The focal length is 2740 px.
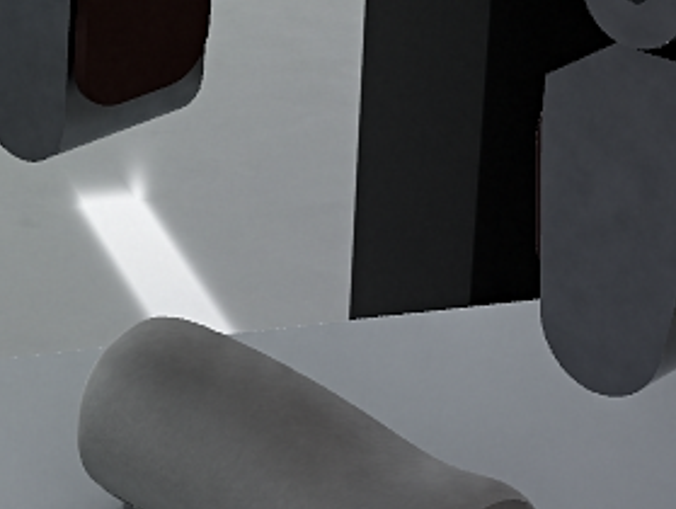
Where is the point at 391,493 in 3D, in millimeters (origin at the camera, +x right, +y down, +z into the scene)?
(8, 37, 425)

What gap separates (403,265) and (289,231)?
113.7 centimetres

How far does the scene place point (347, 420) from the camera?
1.457 feet

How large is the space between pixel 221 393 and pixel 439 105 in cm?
69.7

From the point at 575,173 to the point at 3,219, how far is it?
197.4cm

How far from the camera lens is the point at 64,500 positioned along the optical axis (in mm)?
476

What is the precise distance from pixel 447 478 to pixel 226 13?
2397 mm

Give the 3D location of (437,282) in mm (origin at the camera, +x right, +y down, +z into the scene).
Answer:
(42, 12, 1162)

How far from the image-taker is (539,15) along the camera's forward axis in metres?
1.075

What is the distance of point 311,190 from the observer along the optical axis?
2.407 m

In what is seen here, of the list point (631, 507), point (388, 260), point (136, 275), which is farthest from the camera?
point (136, 275)

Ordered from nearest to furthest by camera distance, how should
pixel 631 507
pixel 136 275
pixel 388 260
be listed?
pixel 631 507, pixel 388 260, pixel 136 275

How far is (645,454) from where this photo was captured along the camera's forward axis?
1.640ft

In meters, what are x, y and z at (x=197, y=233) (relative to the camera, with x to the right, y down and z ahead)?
(-0.119, -0.017, 2.314)

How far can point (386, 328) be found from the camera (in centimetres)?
54.1

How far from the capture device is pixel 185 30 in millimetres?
454

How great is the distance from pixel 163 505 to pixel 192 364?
0.023m

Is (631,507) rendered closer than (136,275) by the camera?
Yes

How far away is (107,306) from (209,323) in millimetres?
85

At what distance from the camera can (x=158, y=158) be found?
96.68 inches

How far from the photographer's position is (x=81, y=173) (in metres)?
2.419
